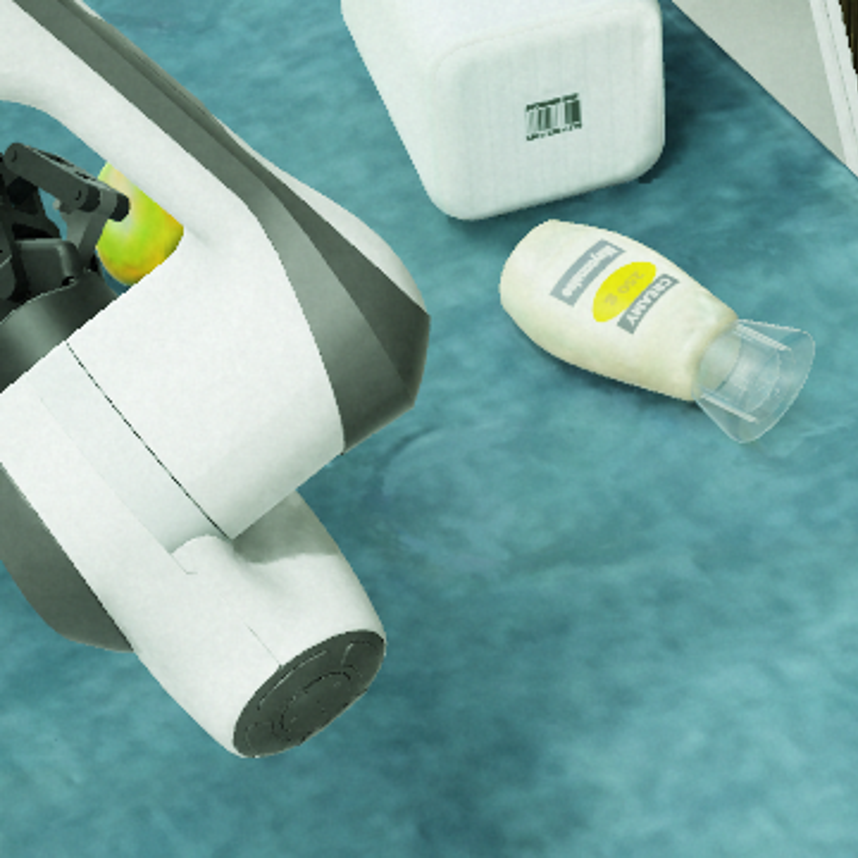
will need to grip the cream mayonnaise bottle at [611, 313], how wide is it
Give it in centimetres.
7
